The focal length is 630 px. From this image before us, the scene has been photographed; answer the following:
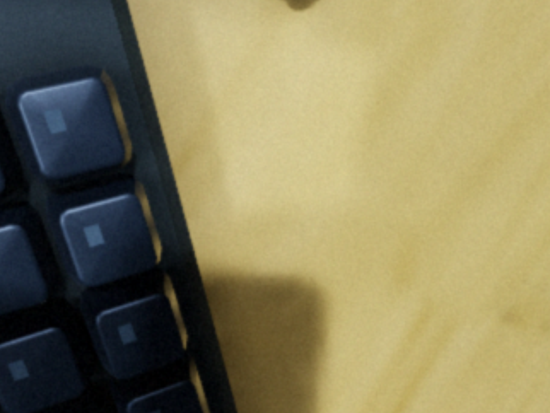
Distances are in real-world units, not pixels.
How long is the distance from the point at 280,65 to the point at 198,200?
0.126 ft

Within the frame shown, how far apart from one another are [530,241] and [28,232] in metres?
0.147

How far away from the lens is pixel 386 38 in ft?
0.540

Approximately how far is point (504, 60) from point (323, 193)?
0.213 feet

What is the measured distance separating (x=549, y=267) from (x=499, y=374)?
3.8 cm

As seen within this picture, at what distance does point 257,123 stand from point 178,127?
0.063 ft

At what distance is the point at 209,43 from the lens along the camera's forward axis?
0.151 m

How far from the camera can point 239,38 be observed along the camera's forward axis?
15.3 cm

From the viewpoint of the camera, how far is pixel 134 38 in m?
0.119

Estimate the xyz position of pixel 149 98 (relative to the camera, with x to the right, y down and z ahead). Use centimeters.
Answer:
(-2.3, -2.0, 12.2)

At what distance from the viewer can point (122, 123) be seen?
11.2 cm

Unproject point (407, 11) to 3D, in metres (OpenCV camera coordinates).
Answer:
(0.034, -0.050, 0.165)

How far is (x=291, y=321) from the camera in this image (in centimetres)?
16.9

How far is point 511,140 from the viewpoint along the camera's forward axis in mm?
182

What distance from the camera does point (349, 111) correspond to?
0.539 feet

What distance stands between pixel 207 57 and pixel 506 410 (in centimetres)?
14.7

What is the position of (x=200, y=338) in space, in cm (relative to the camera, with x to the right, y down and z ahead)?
(-1.6, 2.9, 13.6)

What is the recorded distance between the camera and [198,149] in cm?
15.4
